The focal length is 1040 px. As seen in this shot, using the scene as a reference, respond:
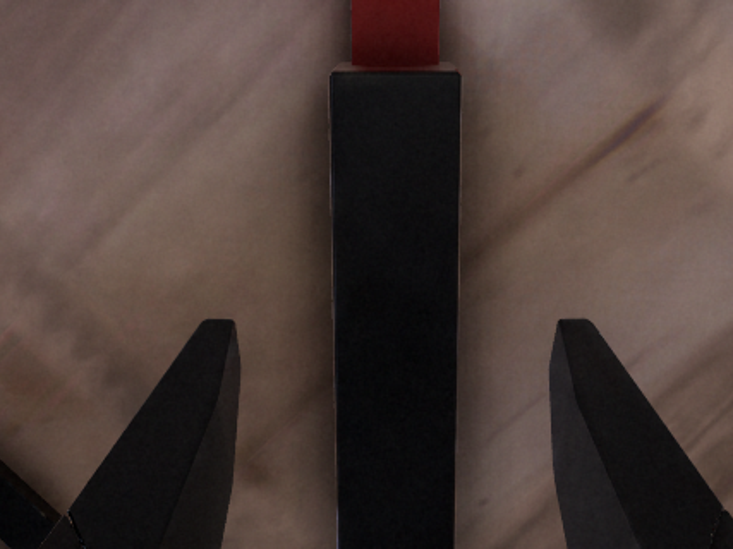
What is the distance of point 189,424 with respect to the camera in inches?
4.53

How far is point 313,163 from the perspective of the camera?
17.8 centimetres

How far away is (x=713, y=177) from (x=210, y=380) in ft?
0.33

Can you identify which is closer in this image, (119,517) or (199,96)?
(119,517)

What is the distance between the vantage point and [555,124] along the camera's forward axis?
0.573 ft

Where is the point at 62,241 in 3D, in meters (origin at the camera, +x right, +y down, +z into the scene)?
(-0.053, -0.006, 0.182)

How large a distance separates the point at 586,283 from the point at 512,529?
50mm

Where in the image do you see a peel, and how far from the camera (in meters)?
[419, 289], 0.162 meters

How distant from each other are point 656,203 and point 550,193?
1.9 cm

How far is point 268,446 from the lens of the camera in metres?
0.19

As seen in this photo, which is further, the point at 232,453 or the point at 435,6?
the point at 435,6

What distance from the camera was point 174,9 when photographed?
17.1cm

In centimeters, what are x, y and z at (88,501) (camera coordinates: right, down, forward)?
(-2.8, 2.3, 10.6)

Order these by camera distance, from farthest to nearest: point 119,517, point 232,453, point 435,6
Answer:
point 435,6
point 232,453
point 119,517

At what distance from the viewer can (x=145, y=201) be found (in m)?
0.18

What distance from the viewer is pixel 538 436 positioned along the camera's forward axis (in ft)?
0.62

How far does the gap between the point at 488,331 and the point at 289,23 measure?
0.06 meters

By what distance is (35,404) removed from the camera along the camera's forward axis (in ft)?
0.63
